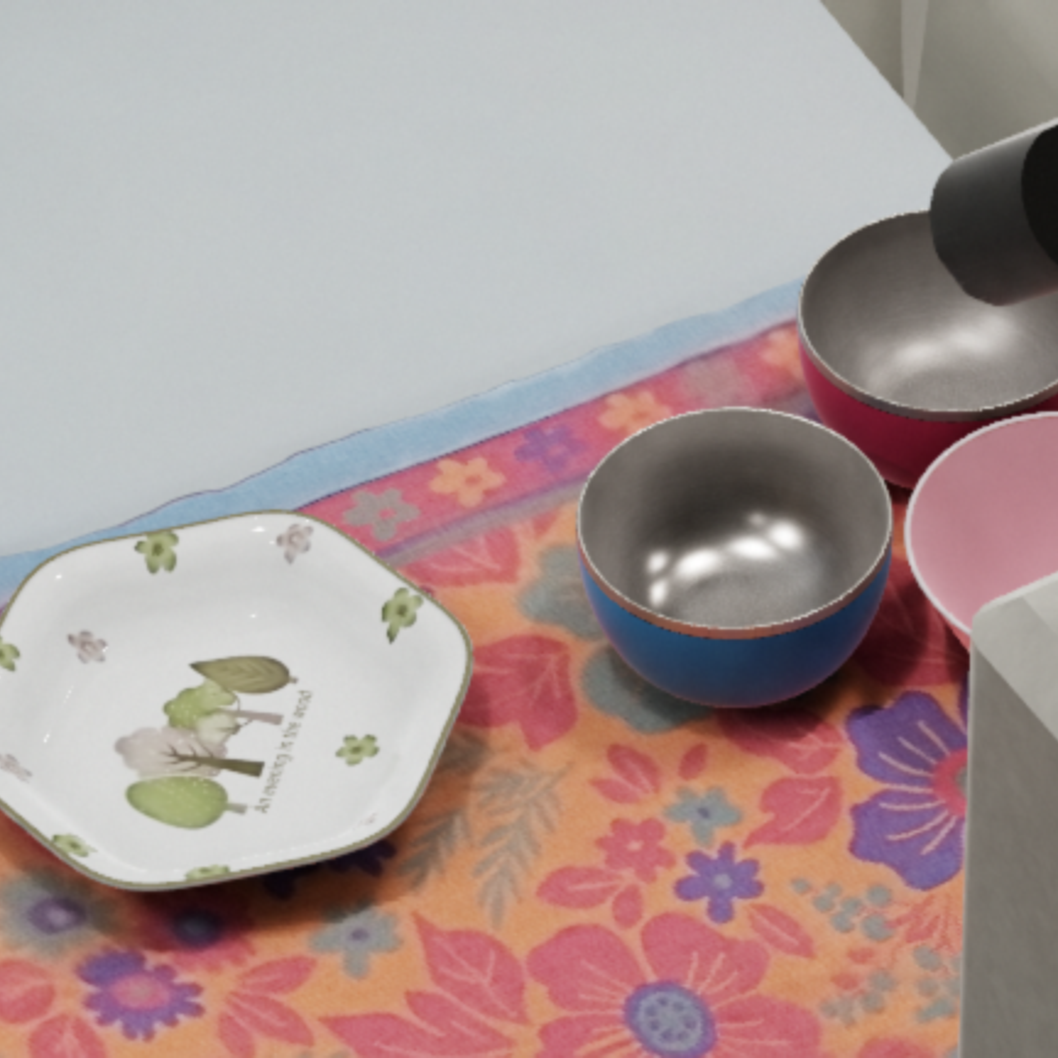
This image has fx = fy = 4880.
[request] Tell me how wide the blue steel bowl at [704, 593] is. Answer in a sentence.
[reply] Edge to edge, the blue steel bowl at [704, 593] spans about 0.4 feet.
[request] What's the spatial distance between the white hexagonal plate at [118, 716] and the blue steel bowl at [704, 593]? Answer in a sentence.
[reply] The white hexagonal plate at [118, 716] and the blue steel bowl at [704, 593] sit about 0.8 feet from each other.
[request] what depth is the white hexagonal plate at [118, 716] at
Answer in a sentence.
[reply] The white hexagonal plate at [118, 716] lies at roughly 6.3 feet from the camera.
